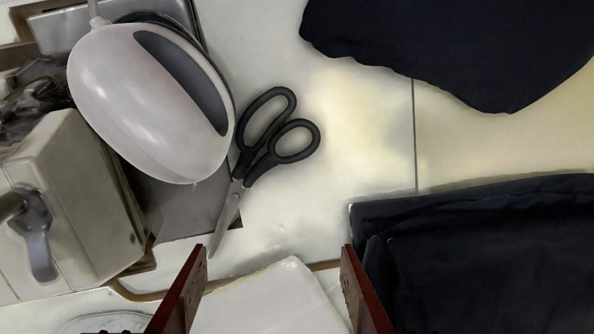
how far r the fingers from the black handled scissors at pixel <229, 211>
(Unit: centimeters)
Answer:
The black handled scissors are located 12.5 cm from the end effector's fingertips.
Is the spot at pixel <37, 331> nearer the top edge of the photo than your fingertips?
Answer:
No.
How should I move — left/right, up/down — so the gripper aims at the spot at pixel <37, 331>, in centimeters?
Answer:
The in-plane displacement between the gripper axis and the spot at pixel <37, 331> amounts to 24.9 cm to the left and 15.7 cm down.
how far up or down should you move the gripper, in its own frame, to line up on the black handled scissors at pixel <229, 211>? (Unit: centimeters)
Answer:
The TCP, moving up or down in the end effector's frame to center on the black handled scissors at pixel <229, 211>, needs to go 2.5 cm down.
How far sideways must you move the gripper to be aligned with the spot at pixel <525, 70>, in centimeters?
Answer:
The lateral move that lines the hand up with the spot at pixel <525, 70> is 20.3 cm to the right.
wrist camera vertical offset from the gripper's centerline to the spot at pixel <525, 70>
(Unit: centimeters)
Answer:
In the gripper frame, the vertical correction needed to align with the spot at pixel <525, 70> is 10.8 cm up.
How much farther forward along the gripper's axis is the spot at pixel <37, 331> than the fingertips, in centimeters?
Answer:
The forward distance from the fingertips along the approach axis to the spot at pixel <37, 331> is 11.0 cm.
